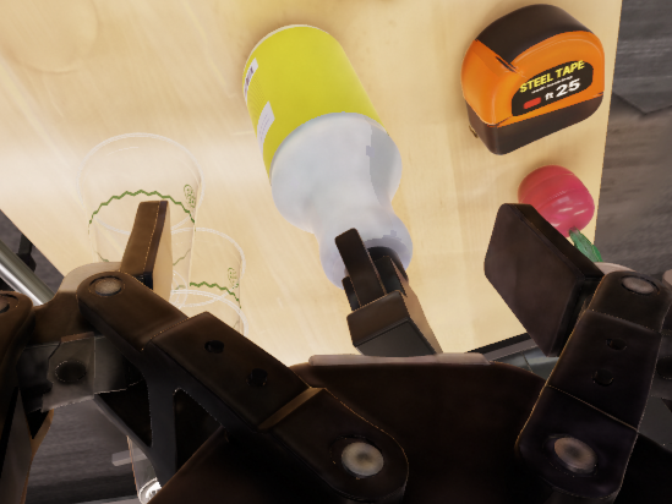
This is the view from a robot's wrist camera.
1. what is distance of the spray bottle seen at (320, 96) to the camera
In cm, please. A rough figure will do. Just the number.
30
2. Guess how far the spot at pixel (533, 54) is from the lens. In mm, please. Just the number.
369
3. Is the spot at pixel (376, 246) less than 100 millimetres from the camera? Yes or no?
No
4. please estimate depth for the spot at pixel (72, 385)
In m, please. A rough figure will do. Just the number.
0.10
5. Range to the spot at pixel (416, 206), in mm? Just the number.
501
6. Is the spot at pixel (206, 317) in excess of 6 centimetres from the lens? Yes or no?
Yes
